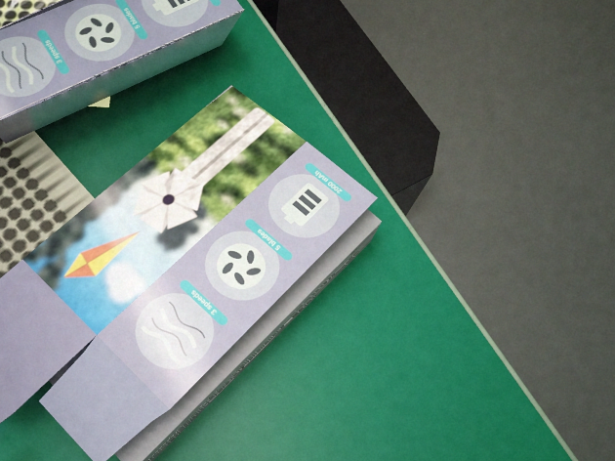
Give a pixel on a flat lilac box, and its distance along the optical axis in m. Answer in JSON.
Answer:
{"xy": [240, 238], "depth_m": 0.401}

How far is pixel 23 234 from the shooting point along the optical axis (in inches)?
17.40

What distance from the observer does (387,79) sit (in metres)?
1.169

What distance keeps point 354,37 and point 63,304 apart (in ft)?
3.110

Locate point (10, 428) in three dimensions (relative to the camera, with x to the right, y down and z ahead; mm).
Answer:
(-192, 128, 396)

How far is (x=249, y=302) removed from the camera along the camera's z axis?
15.10 inches

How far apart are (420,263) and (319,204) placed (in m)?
0.102

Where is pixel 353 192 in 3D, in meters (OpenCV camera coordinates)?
(0.031, -0.025, 0.419)

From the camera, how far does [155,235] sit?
40.0 cm

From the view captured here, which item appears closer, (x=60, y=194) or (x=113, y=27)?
(x=113, y=27)

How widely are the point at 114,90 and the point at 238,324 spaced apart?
0.221 m

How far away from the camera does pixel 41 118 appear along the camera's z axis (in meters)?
0.445

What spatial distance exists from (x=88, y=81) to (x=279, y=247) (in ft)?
0.549

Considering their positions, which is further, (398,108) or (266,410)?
(398,108)

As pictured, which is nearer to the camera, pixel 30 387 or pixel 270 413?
pixel 30 387

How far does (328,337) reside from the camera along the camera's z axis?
0.440 m

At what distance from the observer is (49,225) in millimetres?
447

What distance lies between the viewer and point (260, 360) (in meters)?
0.429
